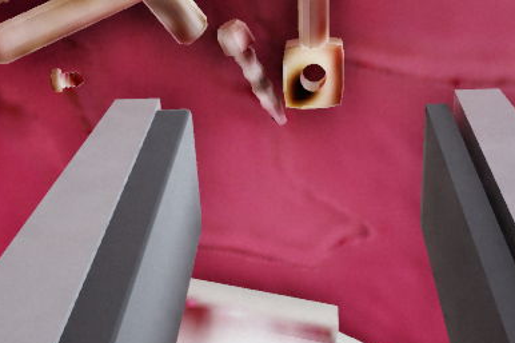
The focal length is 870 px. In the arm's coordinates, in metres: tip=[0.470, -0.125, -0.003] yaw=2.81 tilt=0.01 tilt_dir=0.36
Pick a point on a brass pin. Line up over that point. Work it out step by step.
Brass pin: at (322, 50)
Going straight down, the gripper lands at: (308, 106)
Offset right in the picture ≈ 0.001 m
Offset up in the picture ≈ 0.006 m
Picture right, in the arm's axes = (cos(yaw), sin(yaw)) = (cos(2.81), sin(2.81)) = (-0.946, 0.326)
Picture up, in the arm's axes = (-sin(yaw), cos(yaw)) = (-0.326, -0.946)
Move = offset right × picture right + offset up × picture up = 0.001 × (-0.946, 0.326) + 0.006 × (-0.326, -0.946) = (-0.003, -0.005) m
Goal = tip + move = (0.470, -0.125) + (-0.003, -0.005) = (0.467, -0.130) m
Distance to move = √((-0.003)² + (-0.005)²) = 0.006 m
Lined up to begin with (within 0.02 m)? 0.006 < 0.02, so yes
